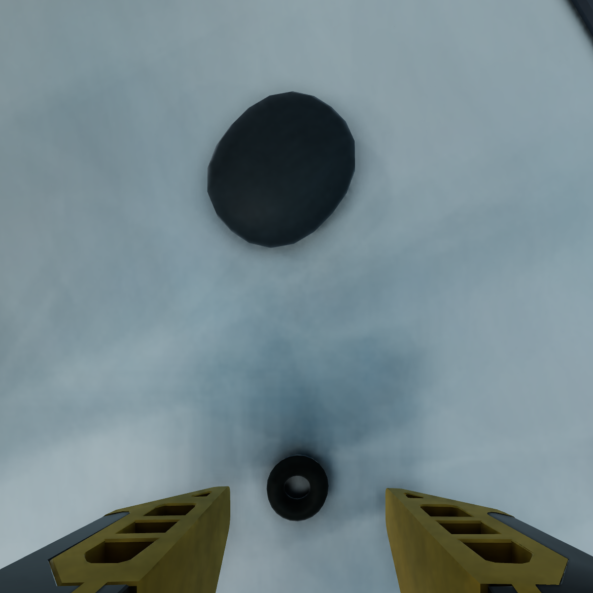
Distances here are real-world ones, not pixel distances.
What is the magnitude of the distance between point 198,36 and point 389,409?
0.185 m

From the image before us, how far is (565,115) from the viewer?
0.119 m

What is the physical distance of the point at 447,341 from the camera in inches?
4.65

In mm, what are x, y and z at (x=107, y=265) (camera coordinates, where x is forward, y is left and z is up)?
(125, 82, 14)

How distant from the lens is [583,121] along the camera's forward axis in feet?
0.388

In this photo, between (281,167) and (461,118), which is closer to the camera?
(281,167)

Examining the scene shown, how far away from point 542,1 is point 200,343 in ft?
0.705

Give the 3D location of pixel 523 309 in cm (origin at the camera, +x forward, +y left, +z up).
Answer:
(11.7, -9.8, -0.5)

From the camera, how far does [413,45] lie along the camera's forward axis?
0.402 feet

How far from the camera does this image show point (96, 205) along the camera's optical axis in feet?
0.415

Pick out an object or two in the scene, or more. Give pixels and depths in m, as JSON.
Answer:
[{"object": "black oval disc", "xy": [268, 183], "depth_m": 0.094}, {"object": "black ring", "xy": [317, 482], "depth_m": 0.112}]

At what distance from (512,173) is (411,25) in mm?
80

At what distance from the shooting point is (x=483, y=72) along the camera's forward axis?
4.76 inches

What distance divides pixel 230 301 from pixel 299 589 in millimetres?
123

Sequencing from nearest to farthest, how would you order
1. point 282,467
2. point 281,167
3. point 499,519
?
point 499,519 → point 281,167 → point 282,467

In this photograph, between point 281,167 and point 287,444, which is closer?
point 281,167

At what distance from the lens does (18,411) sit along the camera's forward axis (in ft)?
0.410

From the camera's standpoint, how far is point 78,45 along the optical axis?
5.09 inches
